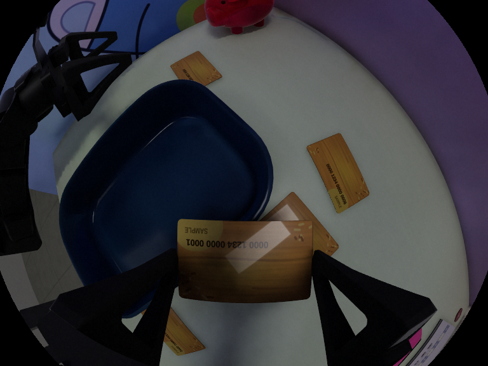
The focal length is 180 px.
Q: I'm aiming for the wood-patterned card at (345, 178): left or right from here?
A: Right, judging by the image.
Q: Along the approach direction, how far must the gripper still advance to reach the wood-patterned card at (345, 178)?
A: About 10.1 cm.
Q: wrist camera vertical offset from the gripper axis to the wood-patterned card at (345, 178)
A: Nudge it 1.9 cm up.
